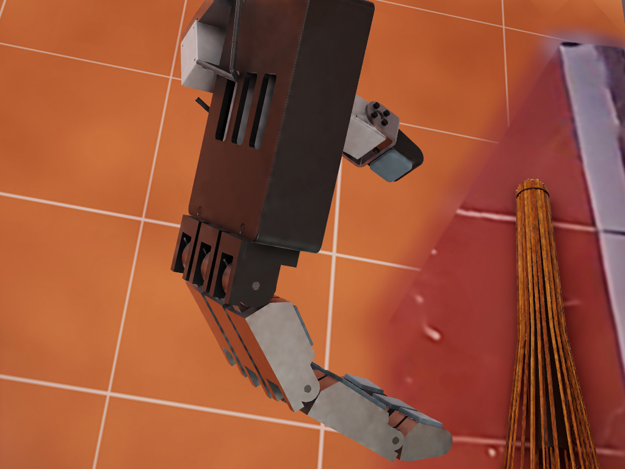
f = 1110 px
**How far is the broom @ (556, 356) from pixel (296, 345)?**
About 45.9 inches.

**in the picture how much farther away pixel (195, 284) is than pixel (298, 129)**
About 3.1 inches.

**Now find how far pixel (258, 315) is from pixel (298, 129).**
About 3.5 inches.

